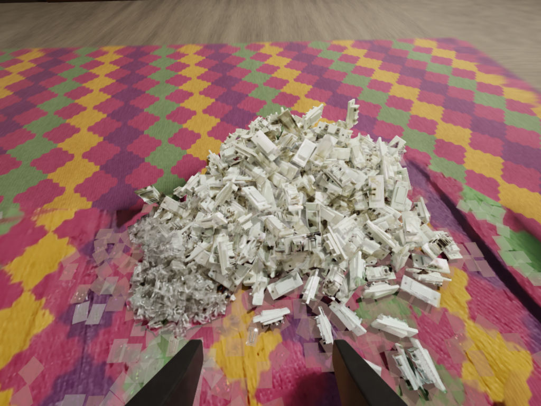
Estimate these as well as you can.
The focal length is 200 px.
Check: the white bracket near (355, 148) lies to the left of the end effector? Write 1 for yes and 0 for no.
0
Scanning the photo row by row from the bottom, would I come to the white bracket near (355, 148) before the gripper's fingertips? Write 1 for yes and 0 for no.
0
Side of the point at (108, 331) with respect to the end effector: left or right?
left
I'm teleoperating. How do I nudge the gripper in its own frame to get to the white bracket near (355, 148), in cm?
right 15.6 cm, up 10.2 cm, forward 30.7 cm
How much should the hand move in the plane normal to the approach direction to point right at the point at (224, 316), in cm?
left 7.0 cm, down 16.2 cm
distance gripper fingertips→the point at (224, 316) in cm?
approximately 27.1 cm
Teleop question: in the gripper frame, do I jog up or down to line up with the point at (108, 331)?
down
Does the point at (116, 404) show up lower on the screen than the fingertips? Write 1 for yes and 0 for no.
1
